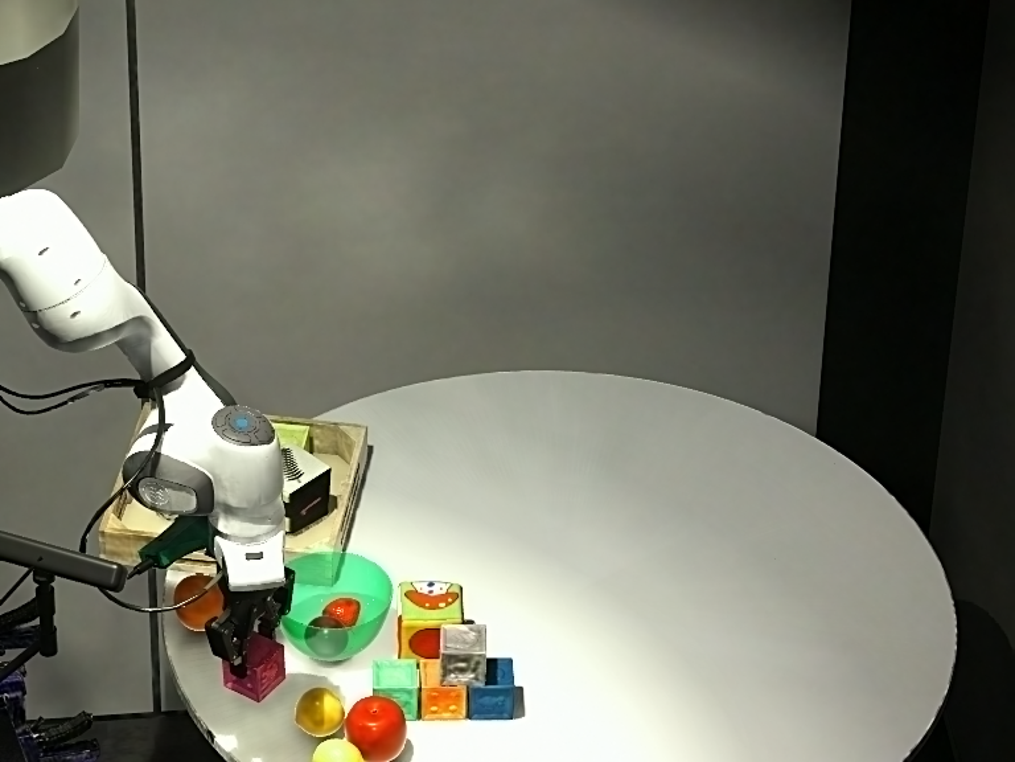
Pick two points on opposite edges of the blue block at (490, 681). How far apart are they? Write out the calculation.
Real size ≈ 7.4 cm
Opposite edges: (490, 657), (490, 719)
Size in pixels = 719 - 657 = 62 px
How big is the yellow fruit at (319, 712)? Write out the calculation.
Real size ≈ 6.0 cm
Opposite edges: (302, 694), (337, 730)
Size in pixels = √((337 - 302)² + (730 - 694)²) = 50 px
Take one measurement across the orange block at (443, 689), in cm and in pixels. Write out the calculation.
Real size ≈ 5.7 cm
Opposite edges: (419, 689), (466, 689)
Size in pixels = 466 - 419 = 47 px
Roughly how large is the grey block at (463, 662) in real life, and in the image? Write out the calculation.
Real size ≈ 7.5 cm
Opposite edges: (463, 624), (463, 686)
Size in pixels = 686 - 624 = 62 px
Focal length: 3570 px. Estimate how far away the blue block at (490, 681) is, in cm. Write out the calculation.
Distance = focal length · real size / size in pixels = 3570 · 7.4 / 62 = 426.1 cm
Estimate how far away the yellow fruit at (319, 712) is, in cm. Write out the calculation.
Distance = focal length · real size / size in pixels = 3570 · 6.0 / 50 = 428.4 cm
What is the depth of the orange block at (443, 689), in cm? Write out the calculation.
Distance = focal length · real size / size in pixels = 3570 · 5.7 / 47 = 433.0 cm
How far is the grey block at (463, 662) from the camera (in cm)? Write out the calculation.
Distance = focal length · real size / size in pixels = 3570 · 7.5 / 62 = 431.9 cm
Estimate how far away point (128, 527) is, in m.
4.613
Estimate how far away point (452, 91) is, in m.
4.855
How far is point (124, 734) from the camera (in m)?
5.406
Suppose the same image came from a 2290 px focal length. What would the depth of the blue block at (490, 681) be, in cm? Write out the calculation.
Distance = focal length · real size / size in pixels = 2290 · 7.4 / 62 = 273.3 cm
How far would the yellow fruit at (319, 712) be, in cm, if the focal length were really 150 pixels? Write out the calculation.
Distance = focal length · real size / size in pixels = 150 · 6.0 / 50 = 18.0 cm
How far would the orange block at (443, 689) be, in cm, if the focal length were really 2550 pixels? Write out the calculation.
Distance = focal length · real size / size in pixels = 2550 · 5.7 / 47 = 309.3 cm
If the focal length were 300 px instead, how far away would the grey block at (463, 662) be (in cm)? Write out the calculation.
Distance = focal length · real size / size in pixels = 300 · 7.5 / 62 = 36.3 cm
